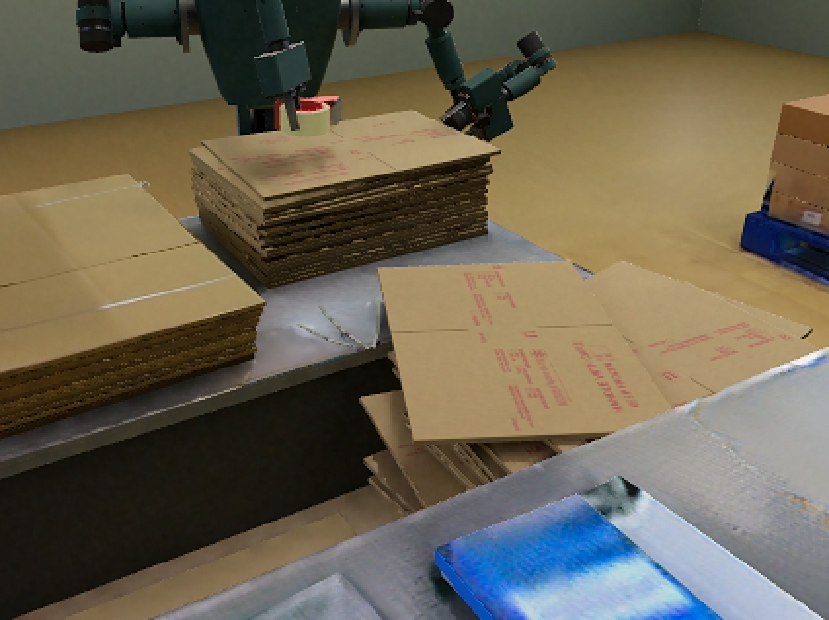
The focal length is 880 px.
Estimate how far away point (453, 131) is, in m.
1.994
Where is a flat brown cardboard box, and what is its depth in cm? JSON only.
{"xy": [283, 155], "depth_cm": 186.6}
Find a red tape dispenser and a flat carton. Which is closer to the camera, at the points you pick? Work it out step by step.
Red tape dispenser: pixel (326, 116), depth ≈ 175.0 cm
Flat carton: pixel (502, 334), depth ≈ 142.0 cm
Comparison: 142.0 < 175.0
Answer: flat carton
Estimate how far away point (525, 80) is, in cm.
202.9
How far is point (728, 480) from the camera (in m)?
0.938
